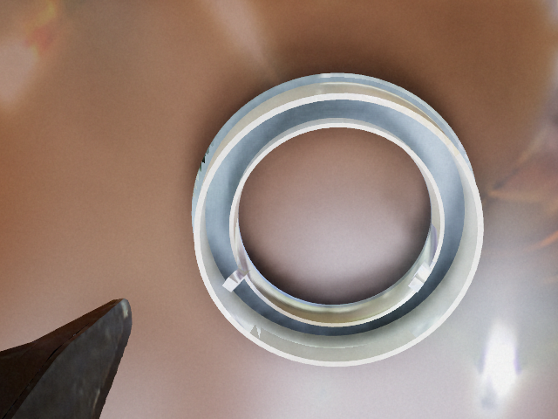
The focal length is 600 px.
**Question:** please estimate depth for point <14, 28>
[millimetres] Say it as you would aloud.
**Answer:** one hundred sixty-four millimetres

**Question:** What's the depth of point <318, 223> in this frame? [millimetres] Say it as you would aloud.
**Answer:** one hundred seventy-seven millimetres

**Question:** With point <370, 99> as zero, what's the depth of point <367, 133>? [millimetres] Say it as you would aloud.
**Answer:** twenty-three millimetres

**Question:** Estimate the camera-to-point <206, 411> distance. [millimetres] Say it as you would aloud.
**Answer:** one hundred ninety-eight millimetres

